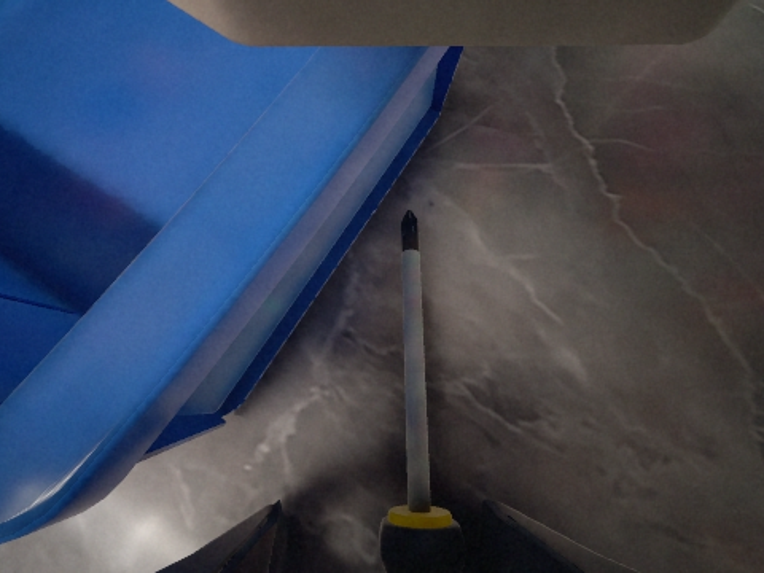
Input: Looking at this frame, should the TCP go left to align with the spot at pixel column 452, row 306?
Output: No.
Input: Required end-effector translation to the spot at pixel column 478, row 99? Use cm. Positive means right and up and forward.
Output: (+3.3, +11.6, +4.4)
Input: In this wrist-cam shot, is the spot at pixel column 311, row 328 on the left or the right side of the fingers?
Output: left
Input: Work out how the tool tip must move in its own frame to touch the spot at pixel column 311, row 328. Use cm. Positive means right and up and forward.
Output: (-1.9, +4.4, +2.0)
